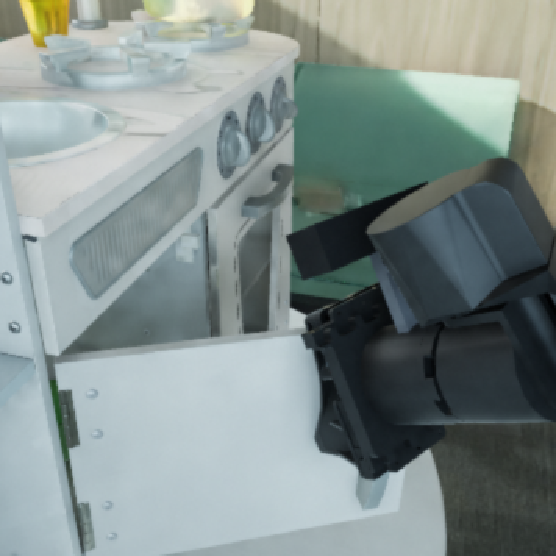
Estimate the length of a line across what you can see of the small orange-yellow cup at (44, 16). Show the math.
Actual span: about 4.2 cm
Endpoints: (25, 16), (68, 16)
Span in the image = 68 - 25 = 43 px
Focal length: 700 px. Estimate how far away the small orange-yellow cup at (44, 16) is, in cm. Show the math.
Distance from the camera = focal length * actual span / span in the image = 700 * 4.2 / 43 = 68.4 cm
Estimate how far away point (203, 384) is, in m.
0.447
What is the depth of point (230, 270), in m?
0.675
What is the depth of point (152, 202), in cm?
49.3
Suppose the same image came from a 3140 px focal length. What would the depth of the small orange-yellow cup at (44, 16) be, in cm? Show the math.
Distance from the camera = focal length * actual span / span in the image = 3140 * 4.2 / 43 = 306.7 cm
